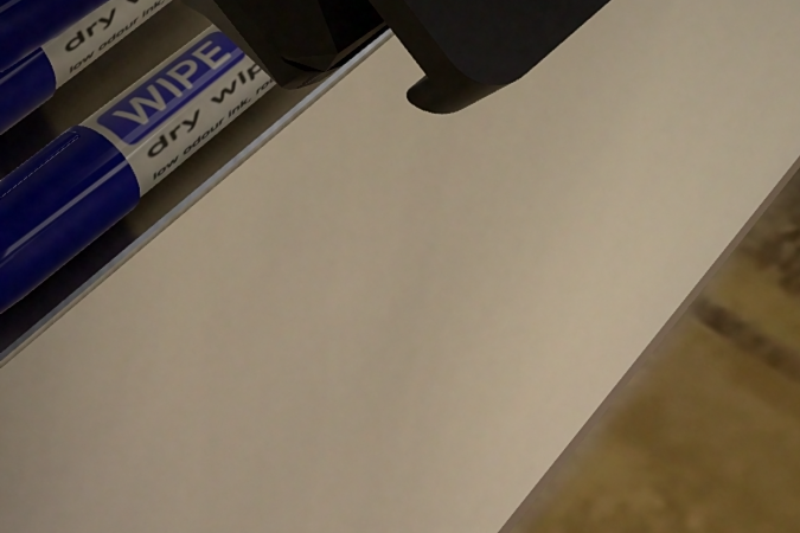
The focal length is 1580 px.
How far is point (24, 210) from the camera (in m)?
0.274
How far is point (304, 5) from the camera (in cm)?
17.3
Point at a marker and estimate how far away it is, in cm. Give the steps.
Position in the image: (173, 96)
Edge pixels: (149, 71), (207, 140)
Size in the image = √((207 − 149)² + (140 − 71)²) = 90 px
Real size ≈ 1.7 cm
Distance = focal length × real size ÷ size in the image = 1580 × 1.7 ÷ 90 = 29.8 cm
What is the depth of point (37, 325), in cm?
26.6
